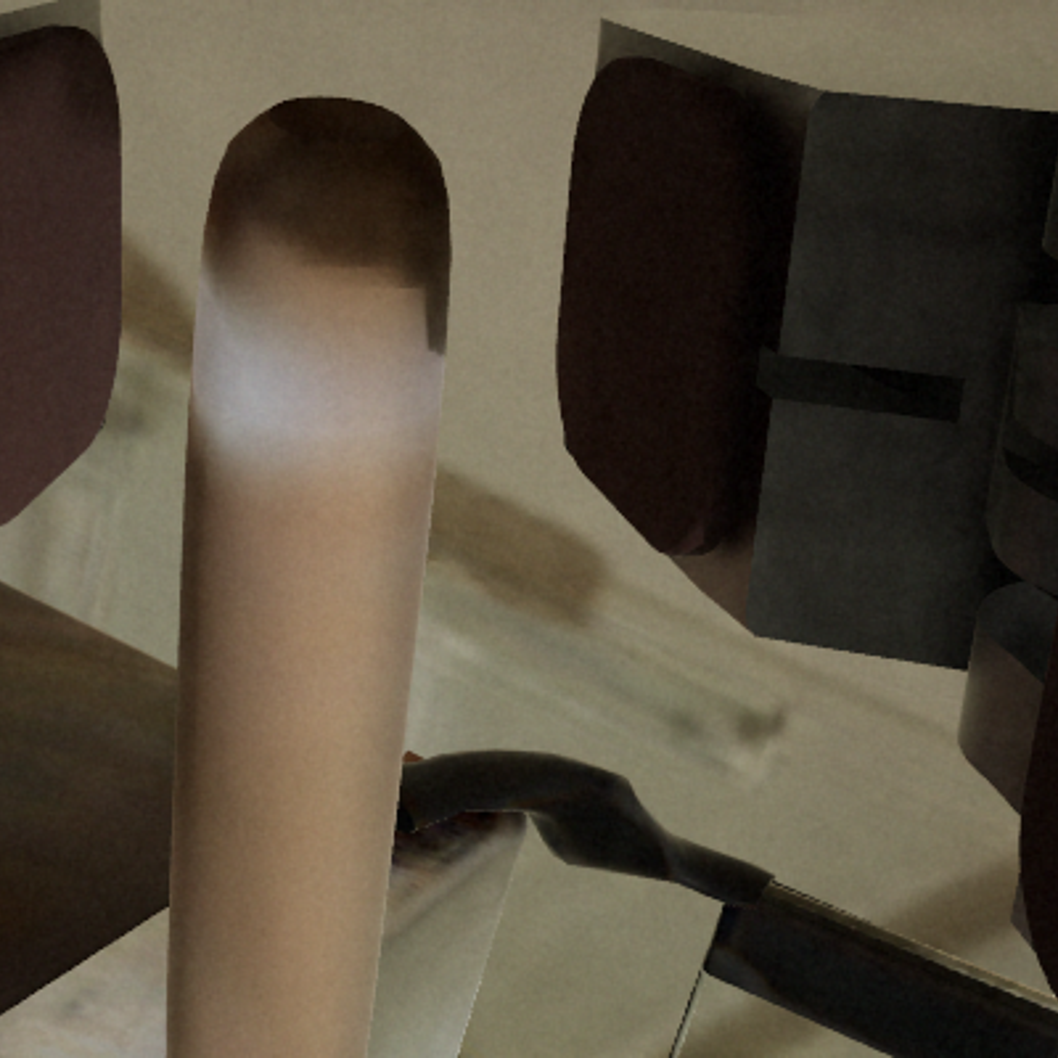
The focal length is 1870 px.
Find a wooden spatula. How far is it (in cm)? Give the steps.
Location: (337, 548)
Opposite edges: (179, 571), (422, 590)
Size in pixels = √((422 − 179)² + (590 − 571)²) = 244 px
Actual size ≈ 2.0 cm
Distance from the camera = focal length × actual size ÷ size in pixels = 1870 × 2.0 ÷ 244 = 15.3 cm
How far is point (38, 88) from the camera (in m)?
0.116
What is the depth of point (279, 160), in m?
0.131
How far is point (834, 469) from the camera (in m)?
0.110
